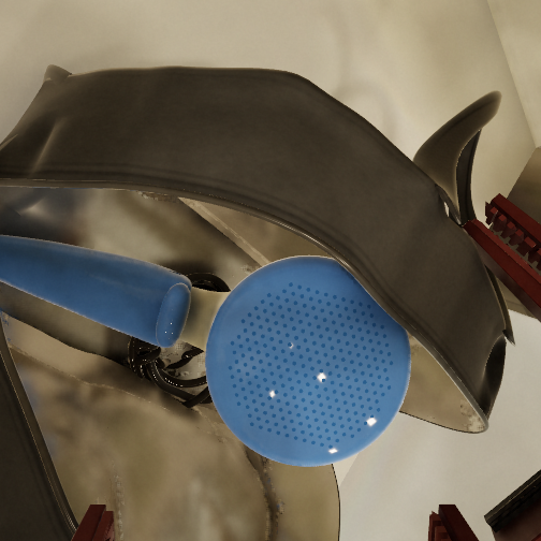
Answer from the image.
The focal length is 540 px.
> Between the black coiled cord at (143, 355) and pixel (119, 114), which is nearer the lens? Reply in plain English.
The closer one is pixel (119, 114).
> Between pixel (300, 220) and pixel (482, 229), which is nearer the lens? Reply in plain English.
The closer one is pixel (300, 220).
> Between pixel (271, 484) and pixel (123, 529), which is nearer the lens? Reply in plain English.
The closer one is pixel (123, 529).
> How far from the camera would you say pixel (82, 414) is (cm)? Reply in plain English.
Approximately 23.1 cm.
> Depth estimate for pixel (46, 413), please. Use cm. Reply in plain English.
Pixel (46, 413) sits about 21.1 cm away.
